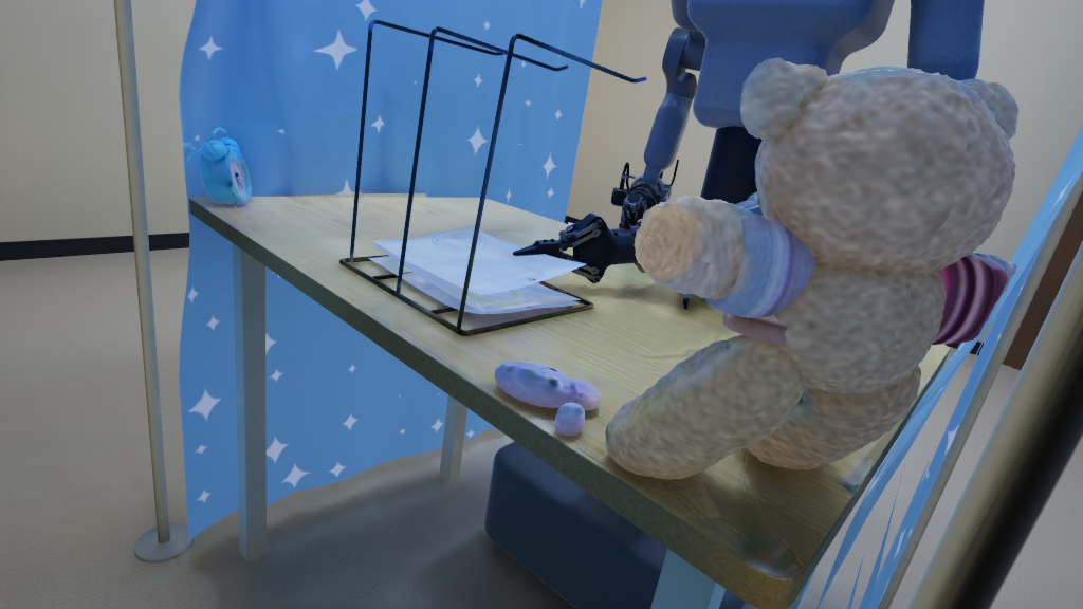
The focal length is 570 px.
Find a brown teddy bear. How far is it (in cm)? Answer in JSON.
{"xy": [902, 225], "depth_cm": 28.3}
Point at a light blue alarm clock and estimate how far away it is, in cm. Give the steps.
Position in the image: (225, 185)
Edges: (211, 135), (235, 207)
Apparent span = √((235 - 211)² + (207 - 135)²) = 76 px
Actual span ≈ 11.4 cm
Depth = focal length × actual span / apparent span = 570 × 11.4 / 76 = 85.5 cm
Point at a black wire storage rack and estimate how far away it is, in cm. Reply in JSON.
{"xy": [453, 328], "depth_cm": 58.1}
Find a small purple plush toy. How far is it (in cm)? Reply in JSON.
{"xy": [527, 387], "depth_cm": 45.2}
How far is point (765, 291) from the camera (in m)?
0.306
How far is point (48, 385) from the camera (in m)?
1.646
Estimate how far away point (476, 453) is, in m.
1.657
